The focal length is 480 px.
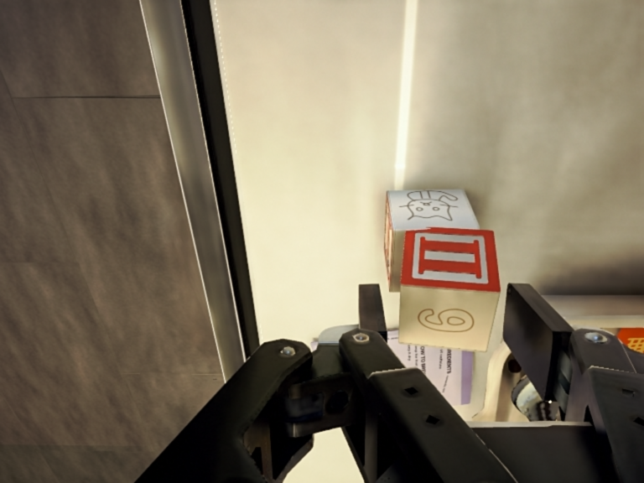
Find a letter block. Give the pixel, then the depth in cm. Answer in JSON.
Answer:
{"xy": [452, 275], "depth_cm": 15.0}

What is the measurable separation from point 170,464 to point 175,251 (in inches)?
50.10

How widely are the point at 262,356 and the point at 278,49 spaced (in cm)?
10.2

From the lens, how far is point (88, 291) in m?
1.392

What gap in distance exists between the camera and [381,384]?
96 mm

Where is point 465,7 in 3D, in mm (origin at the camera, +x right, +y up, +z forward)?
(45, 73, 152)

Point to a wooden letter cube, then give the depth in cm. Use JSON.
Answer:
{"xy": [436, 215], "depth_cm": 17.4}

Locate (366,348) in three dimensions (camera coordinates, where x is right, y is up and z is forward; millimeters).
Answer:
(11, -26, 117)

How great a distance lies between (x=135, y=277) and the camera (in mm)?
1358

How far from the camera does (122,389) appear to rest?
1.646 meters

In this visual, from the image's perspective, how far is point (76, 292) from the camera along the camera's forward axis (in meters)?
1.395

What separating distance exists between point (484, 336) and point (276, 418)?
0.075m

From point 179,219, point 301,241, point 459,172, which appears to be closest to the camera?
point 459,172

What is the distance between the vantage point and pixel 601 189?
0.187 m

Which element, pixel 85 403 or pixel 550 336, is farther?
pixel 85 403

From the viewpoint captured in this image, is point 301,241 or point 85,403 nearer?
point 301,241

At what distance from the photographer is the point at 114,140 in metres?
1.119

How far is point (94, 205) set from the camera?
4.015 feet

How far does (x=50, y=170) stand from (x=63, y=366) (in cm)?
74.3
